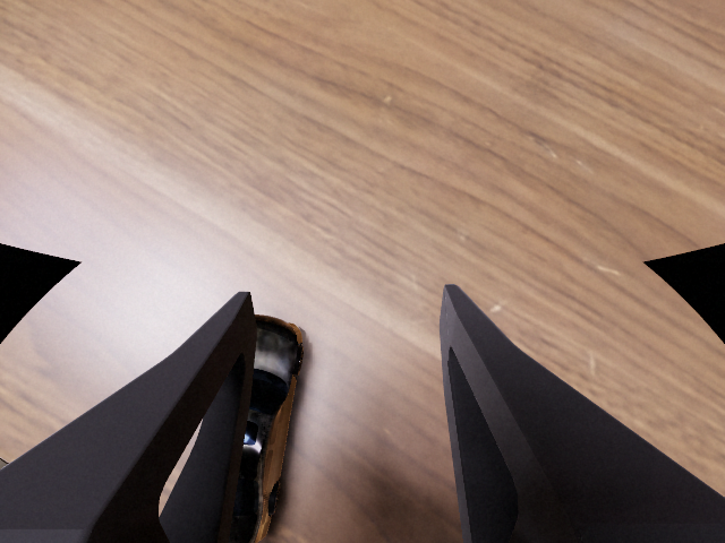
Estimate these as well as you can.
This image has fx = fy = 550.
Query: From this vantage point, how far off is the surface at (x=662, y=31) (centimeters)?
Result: 23.2 centimeters
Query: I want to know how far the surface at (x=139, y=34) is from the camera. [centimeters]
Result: 22.2 centimeters
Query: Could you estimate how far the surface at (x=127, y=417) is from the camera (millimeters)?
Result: 80 millimeters
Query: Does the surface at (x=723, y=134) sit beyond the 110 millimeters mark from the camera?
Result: yes
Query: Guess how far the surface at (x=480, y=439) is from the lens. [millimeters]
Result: 114 millimeters
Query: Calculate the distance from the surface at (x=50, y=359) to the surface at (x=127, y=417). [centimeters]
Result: 14.1 centimeters
